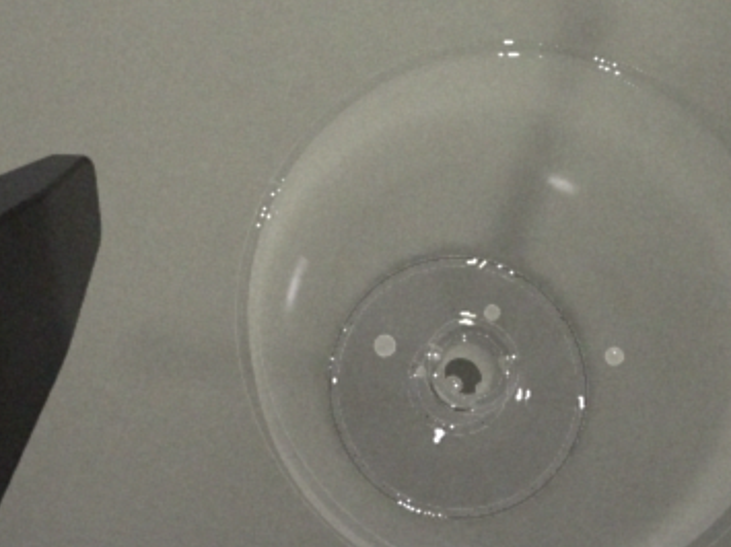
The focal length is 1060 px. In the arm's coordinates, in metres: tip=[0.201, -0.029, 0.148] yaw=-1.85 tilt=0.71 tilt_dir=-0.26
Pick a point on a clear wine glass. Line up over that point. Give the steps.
Clear wine glass: at (583, 233)
Spot straight below the gripper: (472, 291)
Error right in the image ≈ 0.015 m
Error up in the image ≈ 0.007 m
Image right, in the arm's axes = (cos(yaw), sin(yaw)) = (cos(-1.85), sin(-1.85)) = (-0.276, -0.961)
Image up, in the arm's axes = (-sin(yaw), cos(yaw)) = (0.961, -0.276)
Move = error right × image right + error up × image up = 0.015 × (-0.276, -0.961) + 0.007 × (0.961, -0.276) = (0.003, -0.016) m
Goal = tip + move = (0.201, -0.029) + (0.003, -0.016) = (0.204, -0.045) m
Length of the move = √(0.003² + (-0.016)²) = 0.016 m
Lined up to begin with (within 0.02 m)? 0.016 < 0.02, so yes
